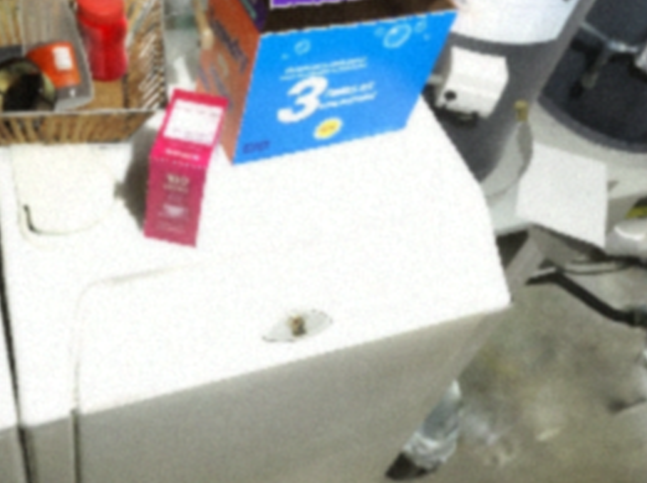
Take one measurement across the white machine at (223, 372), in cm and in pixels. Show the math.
Actual size ~ 56.2 cm
Edges: (77, 418), (485, 292)
Size in pixels = sqrt((485 - 77)**2 + (418 - 292)**2) = 427 px
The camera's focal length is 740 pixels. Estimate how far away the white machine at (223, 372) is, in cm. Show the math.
Distance from the camera = focal length * actual size / size in pixels = 740 * 56.2 / 427 = 97.4 cm
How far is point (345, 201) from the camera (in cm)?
101.4
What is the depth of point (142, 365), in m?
0.871
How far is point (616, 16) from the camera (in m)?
1.750
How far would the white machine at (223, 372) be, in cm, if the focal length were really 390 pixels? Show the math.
Distance from the camera = focal length * actual size / size in pixels = 390 * 56.2 / 427 = 51.3 cm
